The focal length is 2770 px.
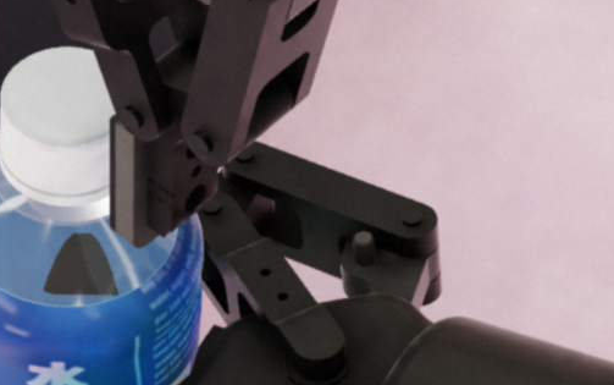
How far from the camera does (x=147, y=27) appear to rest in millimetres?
525

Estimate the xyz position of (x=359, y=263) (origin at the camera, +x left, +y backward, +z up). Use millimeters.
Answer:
(-13, -661, -17)

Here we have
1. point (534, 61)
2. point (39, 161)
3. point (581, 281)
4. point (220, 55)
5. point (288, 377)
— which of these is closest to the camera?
point (220, 55)

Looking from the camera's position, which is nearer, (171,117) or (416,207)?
(171,117)

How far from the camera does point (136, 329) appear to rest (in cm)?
60.4

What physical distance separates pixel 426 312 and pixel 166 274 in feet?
0.75

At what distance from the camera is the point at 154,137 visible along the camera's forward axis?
1.758 feet

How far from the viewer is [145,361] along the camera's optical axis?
24.22 inches

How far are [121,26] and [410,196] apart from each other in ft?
1.13

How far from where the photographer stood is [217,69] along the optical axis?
1.662 feet

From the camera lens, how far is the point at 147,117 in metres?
0.53

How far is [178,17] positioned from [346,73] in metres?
0.35

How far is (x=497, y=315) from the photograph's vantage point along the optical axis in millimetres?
827

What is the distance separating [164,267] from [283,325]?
3.6 centimetres

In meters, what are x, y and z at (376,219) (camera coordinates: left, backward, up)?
(-0.017, -0.662, -0.006)

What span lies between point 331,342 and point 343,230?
5.0 cm

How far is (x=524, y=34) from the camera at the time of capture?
90.2 centimetres

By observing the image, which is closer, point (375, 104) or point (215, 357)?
point (215, 357)

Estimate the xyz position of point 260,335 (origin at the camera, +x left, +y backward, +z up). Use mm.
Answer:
(11, -640, -33)

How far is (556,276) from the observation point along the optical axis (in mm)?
838

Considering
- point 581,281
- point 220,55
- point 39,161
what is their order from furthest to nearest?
point 581,281
point 39,161
point 220,55

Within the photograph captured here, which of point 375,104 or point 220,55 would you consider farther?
point 375,104

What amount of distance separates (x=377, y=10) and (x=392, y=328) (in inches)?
11.13
